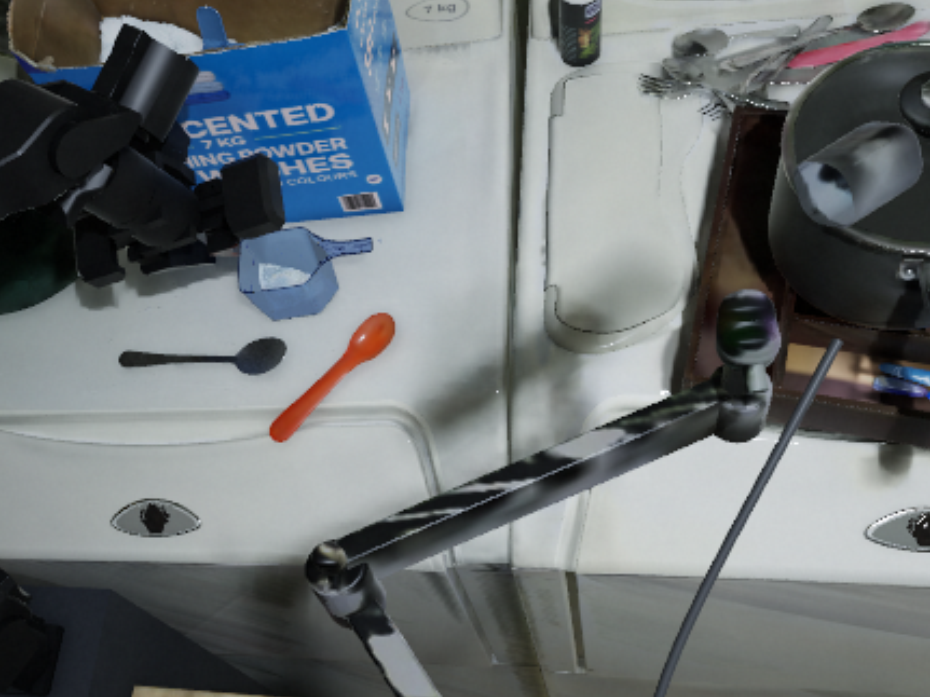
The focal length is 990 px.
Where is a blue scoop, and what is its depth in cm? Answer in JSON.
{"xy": [283, 255], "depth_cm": 97.4}
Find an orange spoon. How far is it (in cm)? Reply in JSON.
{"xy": [376, 326], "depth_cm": 94.5}
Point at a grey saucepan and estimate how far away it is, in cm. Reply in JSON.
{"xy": [831, 270], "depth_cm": 74.4}
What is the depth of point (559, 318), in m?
0.90
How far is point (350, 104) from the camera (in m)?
0.87
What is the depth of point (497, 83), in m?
1.05
